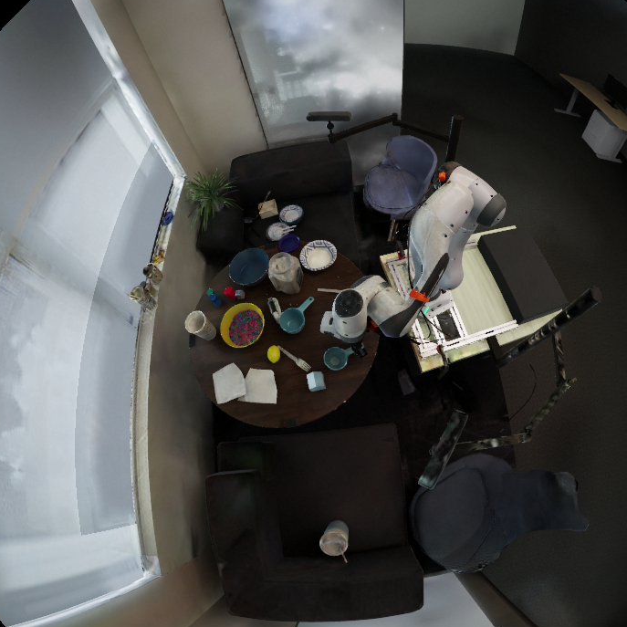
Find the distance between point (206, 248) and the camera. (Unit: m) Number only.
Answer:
2.08
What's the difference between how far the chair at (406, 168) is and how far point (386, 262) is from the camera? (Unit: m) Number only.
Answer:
0.75
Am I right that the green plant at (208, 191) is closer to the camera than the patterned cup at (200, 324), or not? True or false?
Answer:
false
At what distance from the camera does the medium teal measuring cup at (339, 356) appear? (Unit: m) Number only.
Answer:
1.05
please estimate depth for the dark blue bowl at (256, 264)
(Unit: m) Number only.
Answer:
1.27
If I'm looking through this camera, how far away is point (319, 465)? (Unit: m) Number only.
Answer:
1.56
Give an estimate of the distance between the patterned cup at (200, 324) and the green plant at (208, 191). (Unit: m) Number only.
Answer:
1.23
